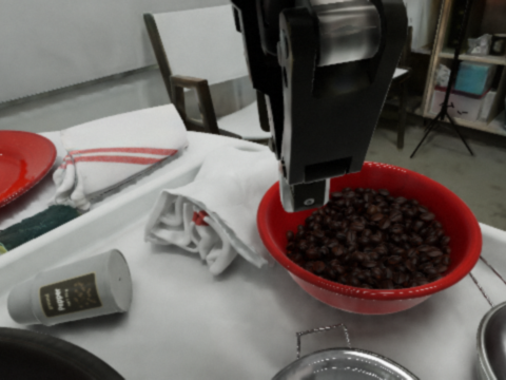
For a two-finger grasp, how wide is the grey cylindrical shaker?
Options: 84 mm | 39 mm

39 mm

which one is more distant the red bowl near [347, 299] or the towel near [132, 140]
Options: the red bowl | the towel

the towel

